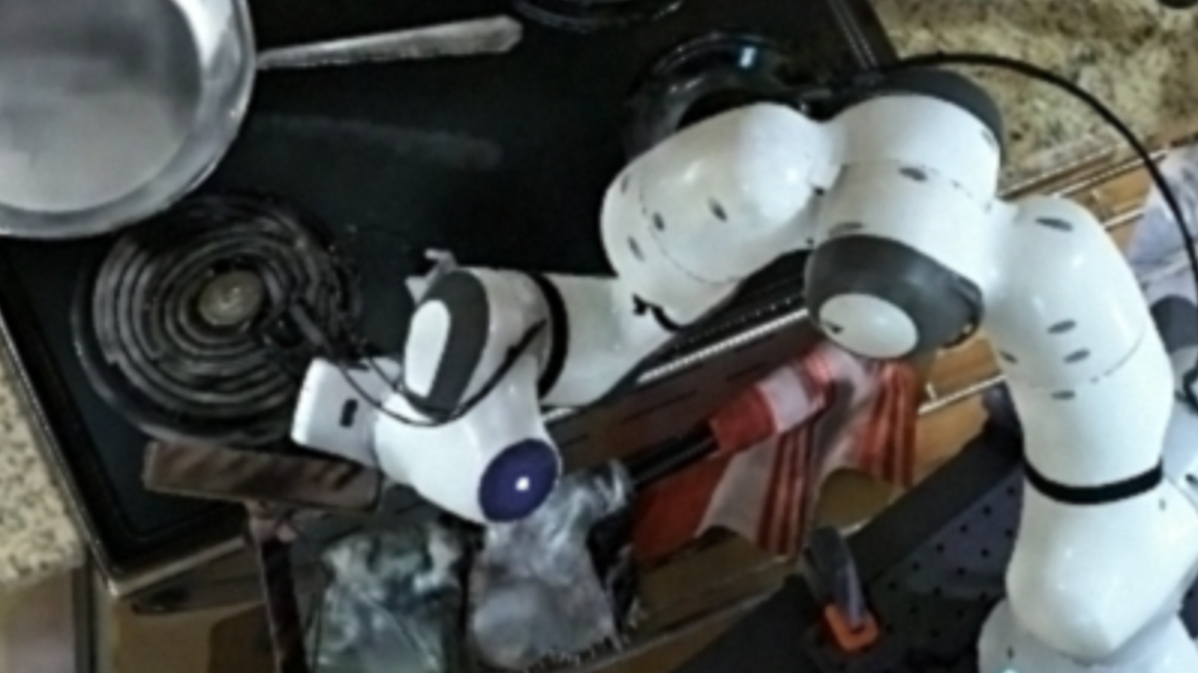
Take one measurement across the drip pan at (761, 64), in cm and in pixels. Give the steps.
Real size ≈ 15.8 cm
Edge pixels: (621, 114), (797, 42)
Size in the image = √((797 − 621)² + (114 − 42)²) = 190 px
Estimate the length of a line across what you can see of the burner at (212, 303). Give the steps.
Real size ≈ 14.8 cm
Edge pixels: (141, 332), (317, 262)
Size in the image = √((317 − 141)² + (332 − 262)²) = 189 px
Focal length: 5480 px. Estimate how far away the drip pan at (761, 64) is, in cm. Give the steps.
Distance from the camera = focal length × real size ÷ size in the image = 5480 × 15.8 ÷ 190 = 455.7 cm
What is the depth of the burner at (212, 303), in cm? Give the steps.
Distance from the camera = focal length × real size ÷ size in the image = 5480 × 14.8 ÷ 189 = 429.1 cm
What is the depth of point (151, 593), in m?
4.275
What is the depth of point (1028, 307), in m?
3.706
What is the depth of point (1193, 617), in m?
4.284
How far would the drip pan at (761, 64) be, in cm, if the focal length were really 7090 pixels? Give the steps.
Distance from the camera = focal length × real size ÷ size in the image = 7090 × 15.8 ÷ 190 = 589.6 cm
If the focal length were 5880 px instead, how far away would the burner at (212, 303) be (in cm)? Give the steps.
Distance from the camera = focal length × real size ÷ size in the image = 5880 × 14.8 ÷ 189 = 460.4 cm
